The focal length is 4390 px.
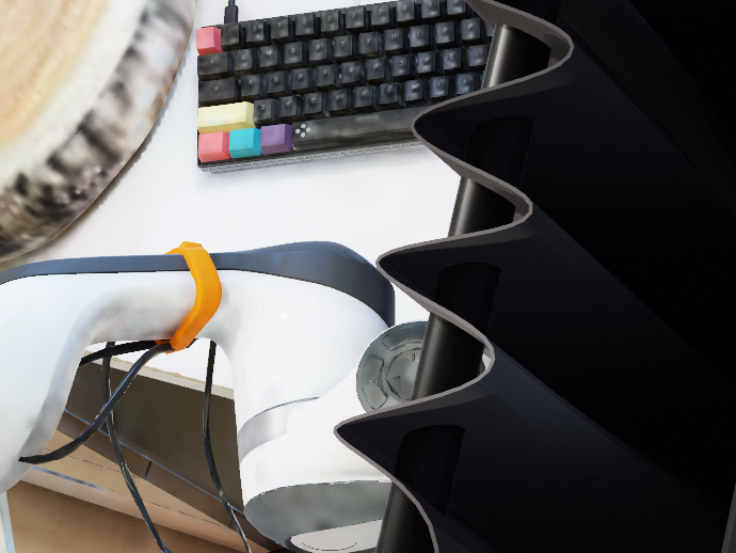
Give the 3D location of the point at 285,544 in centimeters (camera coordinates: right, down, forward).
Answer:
(-4.7, 15.4, 251.3)

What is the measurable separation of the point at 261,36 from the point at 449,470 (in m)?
1.847

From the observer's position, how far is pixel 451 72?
3.032 meters

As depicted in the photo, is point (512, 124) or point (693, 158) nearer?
point (512, 124)

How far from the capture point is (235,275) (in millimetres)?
2520

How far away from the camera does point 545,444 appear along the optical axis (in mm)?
1286

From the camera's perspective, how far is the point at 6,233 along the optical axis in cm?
309.7

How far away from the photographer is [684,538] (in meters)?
1.385

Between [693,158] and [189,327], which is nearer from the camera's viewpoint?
[693,158]

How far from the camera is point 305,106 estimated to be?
3.063 meters

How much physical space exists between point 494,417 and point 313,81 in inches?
71.77

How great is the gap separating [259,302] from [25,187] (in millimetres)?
594

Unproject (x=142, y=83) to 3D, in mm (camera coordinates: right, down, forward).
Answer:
(-159, -136, 3100)

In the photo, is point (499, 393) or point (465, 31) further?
point (465, 31)

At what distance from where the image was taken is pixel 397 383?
243.9 cm

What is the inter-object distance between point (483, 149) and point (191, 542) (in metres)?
2.612

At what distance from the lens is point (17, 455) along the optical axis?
7.862ft
